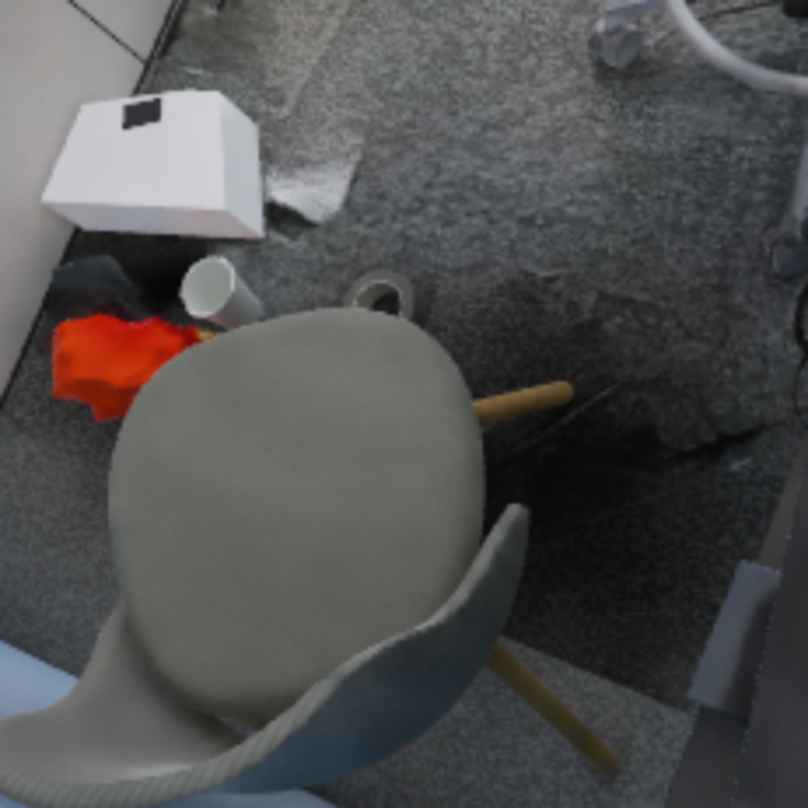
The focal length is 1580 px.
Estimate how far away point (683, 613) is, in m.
2.041
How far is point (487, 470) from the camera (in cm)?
219.5
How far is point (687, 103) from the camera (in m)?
2.203
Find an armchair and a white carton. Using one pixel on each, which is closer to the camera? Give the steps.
Armchair: at (351, 442), depth ~ 172.7 cm
White carton: at (145, 159), depth ~ 239.7 cm
Depths: 172.7 < 239.7
Closer: armchair
